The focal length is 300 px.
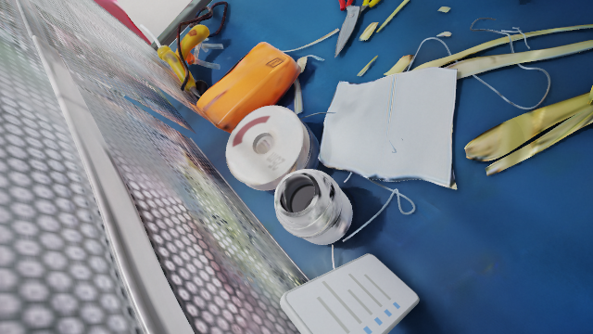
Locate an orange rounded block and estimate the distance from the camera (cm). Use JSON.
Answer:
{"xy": [223, 102], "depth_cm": 47.2}

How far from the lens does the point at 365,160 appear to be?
39.6 cm

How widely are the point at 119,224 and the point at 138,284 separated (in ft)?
0.135

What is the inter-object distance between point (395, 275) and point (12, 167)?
12.93 inches

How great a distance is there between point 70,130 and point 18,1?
37.1cm

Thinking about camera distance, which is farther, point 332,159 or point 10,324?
point 332,159

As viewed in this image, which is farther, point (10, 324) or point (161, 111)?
point (161, 111)

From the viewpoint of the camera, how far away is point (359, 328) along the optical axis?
0.242 metres

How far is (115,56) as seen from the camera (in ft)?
1.206

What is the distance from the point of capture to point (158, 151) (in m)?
0.348

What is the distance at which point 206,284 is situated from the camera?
203mm

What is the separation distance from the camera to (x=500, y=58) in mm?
376

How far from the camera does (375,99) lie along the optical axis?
0.424 meters

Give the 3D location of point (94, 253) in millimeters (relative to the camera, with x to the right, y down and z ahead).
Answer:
(-99, 42, 149)

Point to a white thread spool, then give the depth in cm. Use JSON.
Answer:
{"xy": [325, 216], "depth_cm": 31.6}

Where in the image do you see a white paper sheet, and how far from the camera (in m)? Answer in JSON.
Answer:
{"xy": [360, 123], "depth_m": 0.417}

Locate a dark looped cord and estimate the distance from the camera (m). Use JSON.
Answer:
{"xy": [205, 17], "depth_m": 0.631}

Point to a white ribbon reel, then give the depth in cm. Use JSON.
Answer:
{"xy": [258, 165], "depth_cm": 39.8}

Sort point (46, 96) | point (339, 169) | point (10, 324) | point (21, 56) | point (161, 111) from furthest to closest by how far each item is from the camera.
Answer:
point (161, 111) > point (339, 169) > point (21, 56) > point (46, 96) > point (10, 324)

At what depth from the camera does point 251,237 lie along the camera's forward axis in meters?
0.352

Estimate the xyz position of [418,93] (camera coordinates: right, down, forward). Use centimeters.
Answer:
(16.1, -9.7, 40.2)

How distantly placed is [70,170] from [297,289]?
18.3 centimetres

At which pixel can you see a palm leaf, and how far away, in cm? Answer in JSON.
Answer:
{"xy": [544, 116], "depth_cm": 32.8}
